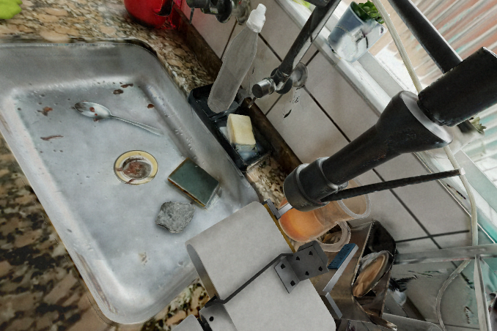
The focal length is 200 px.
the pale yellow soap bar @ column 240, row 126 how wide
Something like 61mm.

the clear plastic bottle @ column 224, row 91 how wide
Something like 51mm.

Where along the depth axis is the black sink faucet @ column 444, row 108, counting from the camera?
About 108mm from the camera.

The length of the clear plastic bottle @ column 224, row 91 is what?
I'd say 200mm.

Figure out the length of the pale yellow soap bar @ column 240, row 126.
Roughly 93mm.

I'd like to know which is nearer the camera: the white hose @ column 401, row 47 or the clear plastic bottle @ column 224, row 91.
The white hose is nearer the lens.

